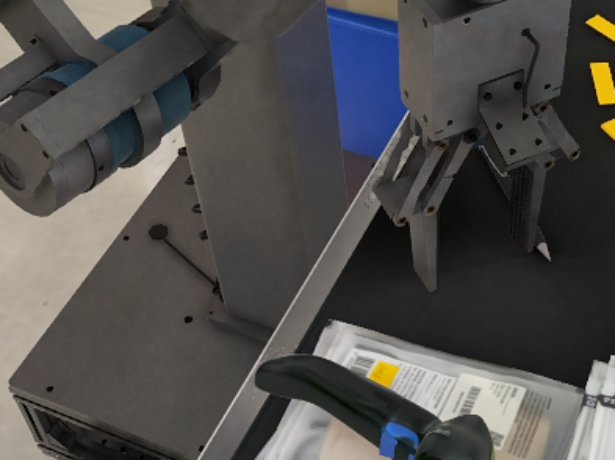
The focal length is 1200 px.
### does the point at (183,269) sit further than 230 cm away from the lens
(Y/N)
N

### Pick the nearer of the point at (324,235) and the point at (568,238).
The point at (568,238)

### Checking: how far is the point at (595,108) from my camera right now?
99 cm

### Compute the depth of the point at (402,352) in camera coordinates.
80 cm

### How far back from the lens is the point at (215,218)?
145 cm

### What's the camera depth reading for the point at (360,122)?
194 cm

